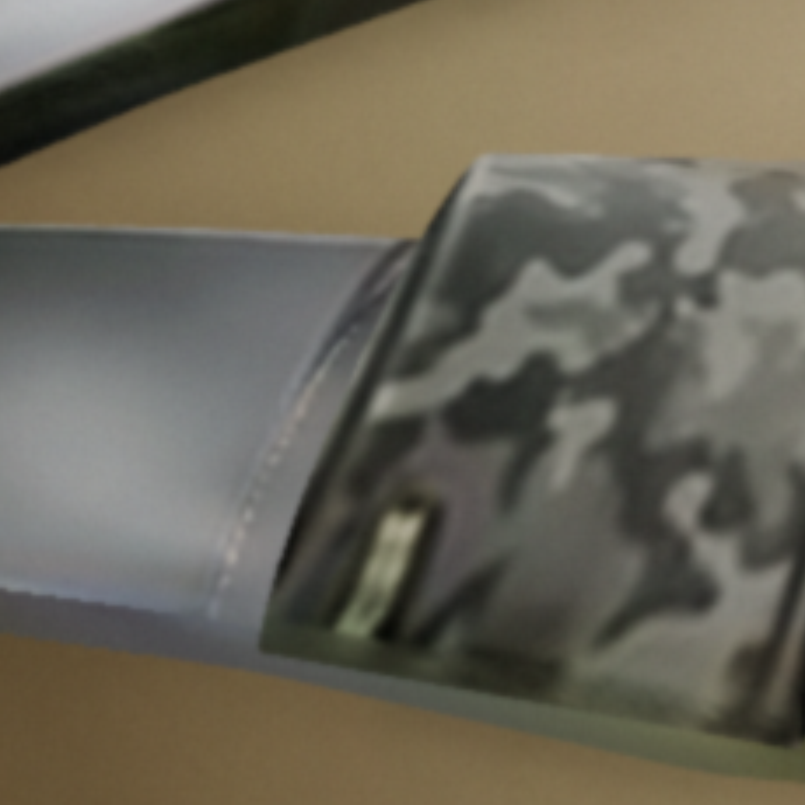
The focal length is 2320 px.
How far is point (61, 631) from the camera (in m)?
0.435
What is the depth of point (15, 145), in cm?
50.4
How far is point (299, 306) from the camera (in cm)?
44.7
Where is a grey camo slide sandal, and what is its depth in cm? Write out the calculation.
Location: (138, 453)
Endpoints: (499, 727), (509, 154)
Apparent span = √((509 - 499)² + (727 - 154)²) = 573 px
True span ≈ 10.1 cm
Depth = focal length · true span / apparent span = 2320 · 10.1 / 573 = 40.9 cm
